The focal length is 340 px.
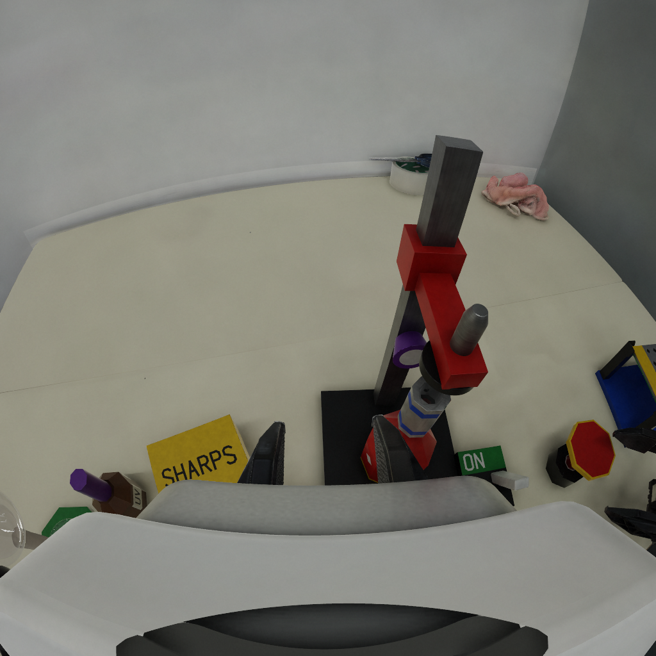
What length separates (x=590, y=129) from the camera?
535mm

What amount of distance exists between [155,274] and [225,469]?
34.2cm

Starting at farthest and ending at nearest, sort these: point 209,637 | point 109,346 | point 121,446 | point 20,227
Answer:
point 20,227, point 109,346, point 121,446, point 209,637

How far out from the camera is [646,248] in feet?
1.60

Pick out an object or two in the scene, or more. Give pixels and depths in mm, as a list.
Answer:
- pink towel (531, 200): 606 mm
- sleeve (412, 412): 200 mm
- stand (434, 274): 188 mm
- purple bottle cap (84, 481): 196 mm

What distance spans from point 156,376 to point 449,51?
0.75m

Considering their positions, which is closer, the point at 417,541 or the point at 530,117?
the point at 417,541

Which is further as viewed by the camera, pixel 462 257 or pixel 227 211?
pixel 227 211

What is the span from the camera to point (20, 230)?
511 mm

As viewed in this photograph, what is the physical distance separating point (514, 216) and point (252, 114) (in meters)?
0.56

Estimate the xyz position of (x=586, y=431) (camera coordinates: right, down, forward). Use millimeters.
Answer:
(258, 103, 258)

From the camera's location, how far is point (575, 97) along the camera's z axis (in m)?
0.54

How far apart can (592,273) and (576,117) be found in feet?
1.40

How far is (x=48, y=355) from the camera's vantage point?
0.36 meters

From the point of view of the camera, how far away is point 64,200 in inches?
20.24

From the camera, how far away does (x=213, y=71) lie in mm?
437

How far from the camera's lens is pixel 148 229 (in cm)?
54.7

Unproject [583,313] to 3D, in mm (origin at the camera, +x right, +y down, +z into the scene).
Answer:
(416, -23, 442)
